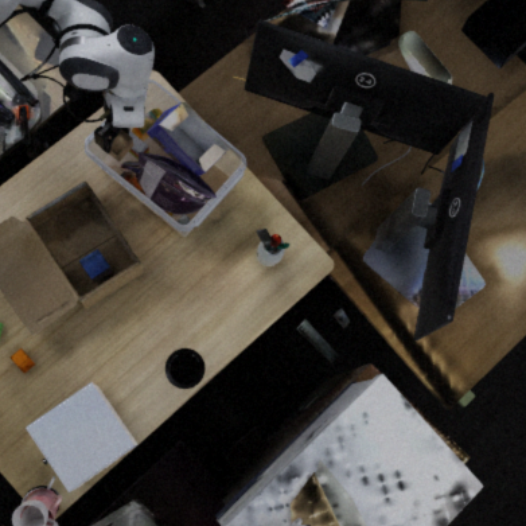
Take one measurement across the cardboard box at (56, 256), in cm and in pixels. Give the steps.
Real size ≈ 29.4 cm
Edge pixels: (2, 292), (114, 220)
Size in the image = √((114 − 2)² + (292 − 220)²) = 133 px
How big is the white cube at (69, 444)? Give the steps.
Real size ≈ 18.1 cm
Edge pixels: (44, 462), (116, 413)
Size in the image = √((116 − 44)² + (462 − 413)²) = 87 px
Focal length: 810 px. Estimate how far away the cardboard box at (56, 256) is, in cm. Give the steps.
Distance from the camera = focal length × real size ÷ size in the image = 810 × 29.4 ÷ 133 = 179.1 cm
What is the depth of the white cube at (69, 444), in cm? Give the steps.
Distance from the camera = focal length × real size ÷ size in the image = 810 × 18.1 ÷ 87 = 168.5 cm
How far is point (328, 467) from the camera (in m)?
1.788
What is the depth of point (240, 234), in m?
2.000
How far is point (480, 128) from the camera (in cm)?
179.8
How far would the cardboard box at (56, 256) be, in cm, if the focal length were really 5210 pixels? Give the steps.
Distance from the camera = focal length × real size ÷ size in the image = 5210 × 29.4 ÷ 133 = 1151.7 cm
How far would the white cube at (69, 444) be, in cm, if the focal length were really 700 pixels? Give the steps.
Distance from the camera = focal length × real size ÷ size in the image = 700 × 18.1 ÷ 87 = 145.6 cm
